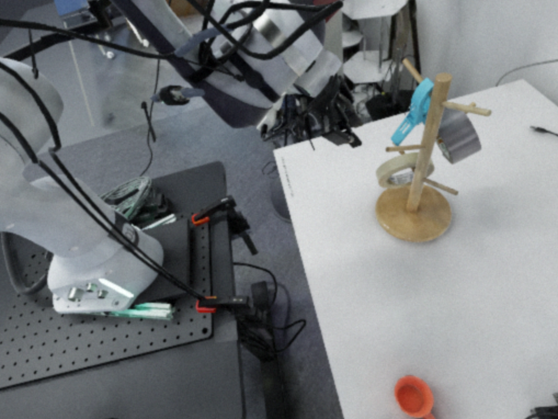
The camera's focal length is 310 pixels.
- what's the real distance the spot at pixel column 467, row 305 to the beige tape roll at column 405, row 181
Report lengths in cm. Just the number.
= 27.9
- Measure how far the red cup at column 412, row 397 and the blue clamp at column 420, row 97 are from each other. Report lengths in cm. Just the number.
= 49.6
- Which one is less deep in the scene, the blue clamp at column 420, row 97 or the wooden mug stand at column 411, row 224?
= blue clamp
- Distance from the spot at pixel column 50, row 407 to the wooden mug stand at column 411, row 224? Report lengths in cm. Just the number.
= 77.7
